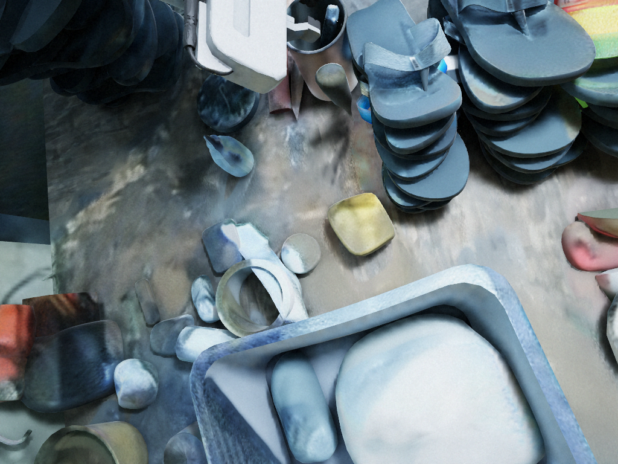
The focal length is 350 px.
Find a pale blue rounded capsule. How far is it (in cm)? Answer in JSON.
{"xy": [312, 420], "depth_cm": 40.9}
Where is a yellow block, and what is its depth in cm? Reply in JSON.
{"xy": [354, 214], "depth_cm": 43.5}
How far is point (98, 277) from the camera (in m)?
0.575
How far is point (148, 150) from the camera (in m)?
0.577
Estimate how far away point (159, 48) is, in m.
0.494
